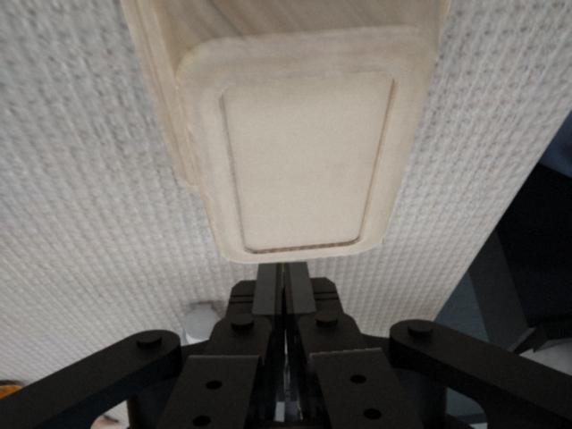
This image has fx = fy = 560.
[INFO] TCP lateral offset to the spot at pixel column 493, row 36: Right: 4 inches
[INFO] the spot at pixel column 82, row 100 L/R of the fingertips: Left
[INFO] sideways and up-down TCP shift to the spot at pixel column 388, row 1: Right: 1 inch and up: 3 inches
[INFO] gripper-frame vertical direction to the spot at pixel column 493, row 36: Up
